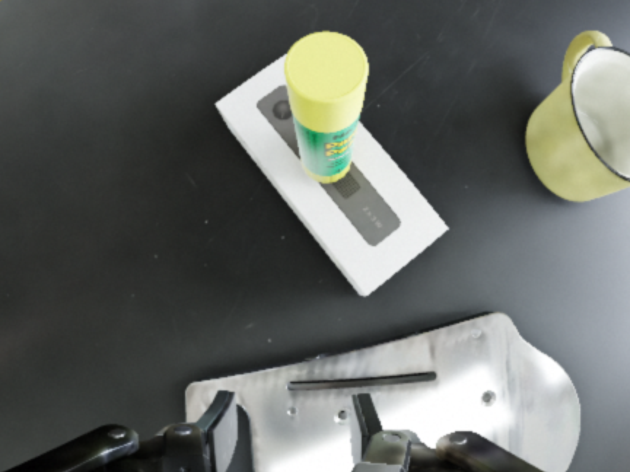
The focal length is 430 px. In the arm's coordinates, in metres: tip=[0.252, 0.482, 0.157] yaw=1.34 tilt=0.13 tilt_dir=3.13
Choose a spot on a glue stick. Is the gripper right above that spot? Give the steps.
Glue stick: at (324, 166)
Going straight down, the gripper lands at: (306, 365)
Gap right in the picture ≈ 0.012 m
Gap up in the picture ≈ 0.113 m
Picture right, in the arm's axes = (cos(yaw), sin(yaw)) = (cos(1.34), sin(1.34)) = (0.229, 0.973)
Picture up, in the arm's axes = (-sin(yaw), cos(yaw)) = (-0.973, 0.229)
Move = gap right × picture right + gap up × picture up = 0.012 × (0.229, 0.973) + 0.113 × (-0.973, 0.229) = (-0.107, 0.038) m
New position = tip + move = (0.252, 0.482) + (-0.107, 0.038) = (0.145, 0.520) m
Length of the move = √((-0.107)² + 0.038²) = 0.114 m
Lined up (within 0.02 m)? 0.114 ≥ 0.02, so no
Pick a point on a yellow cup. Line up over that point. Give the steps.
Yellow cup: at (624, 126)
Going straight down, the gripper lands at: (306, 365)
Gap right in the picture ≈ 0.246 m
Gap up in the picture ≈ 0.165 m
Picture right, in the arm's axes = (cos(yaw), sin(yaw)) = (cos(1.34), sin(1.34)) = (0.229, 0.973)
Picture up, in the arm's axes = (-sin(yaw), cos(yaw)) = (-0.973, 0.229)
Move = gap right × picture right + gap up × picture up = 0.246 × (0.229, 0.973) + 0.165 × (-0.973, 0.229) = (-0.104, 0.277) m
New position = tip + move = (0.252, 0.482) + (-0.104, 0.277) = (0.148, 0.759) m
Length of the move = √((-0.104)² + 0.277²) = 0.296 m
Already lined up (within 0.02 m)? 0.296 ≥ 0.02, so no
